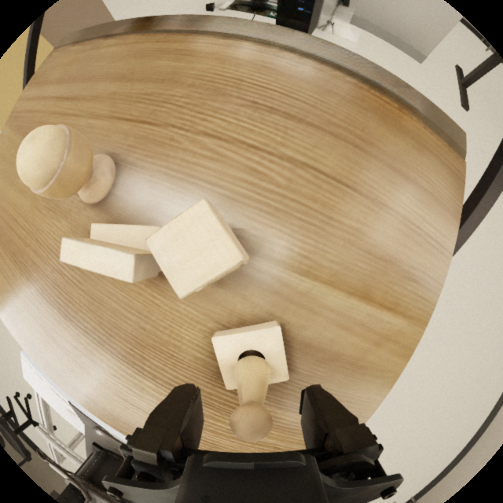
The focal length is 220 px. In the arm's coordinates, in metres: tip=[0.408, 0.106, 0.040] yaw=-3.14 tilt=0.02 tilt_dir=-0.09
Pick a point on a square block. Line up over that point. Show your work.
Square block: pixel (242, 338)
Where the gripper would land: (253, 370)
Offset right in the image ≈ -0.007 m
Offset up in the image ≈ 0.024 m
Image right, in the arm's axes = (cos(yaw), sin(yaw)) = (cos(-3.14), sin(-3.14)) = (-1.000, -0.002)
Image up, in the arm's axes = (-sin(yaw), cos(yaw)) = (0.002, -1.000)
Move = offset right × image right + offset up × image up = -0.007 × (-1.000, -0.002) + 0.024 × (0.002, -1.000) = (0.007, -0.024) m
Target = tip + move = (0.408, 0.106) + (0.007, -0.024) = (0.415, 0.082) m
Length of the move = √(0.007² + (-0.024)²) = 0.025 m
Lined up before moving (within 0.02 m)? 0.025 ≥ 0.02, so no
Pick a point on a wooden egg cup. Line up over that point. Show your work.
Wooden egg cup: pixel (97, 177)
Where the gripper would land: (253, 370)
Offset right in the image ≈ -0.117 m
Offset up in the image ≈ 0.135 m
Image right, in the arm's axes = (cos(yaw), sin(yaw)) = (cos(-3.14), sin(-3.14)) = (-1.000, -0.002)
Image up, in the arm's axes = (-sin(yaw), cos(yaw)) = (0.002, -1.000)
Move = offset right × image right + offset up × image up = -0.117 × (-1.000, -0.002) + 0.135 × (0.002, -1.000) = (0.117, -0.135) m
Target = tip + move = (0.408, 0.106) + (0.117, -0.135) = (0.525, -0.029) m
Length of the move = √(0.117² + (-0.135)²) = 0.179 m
Lined up before moving (within 0.02 m)? 0.179 ≥ 0.02, so no
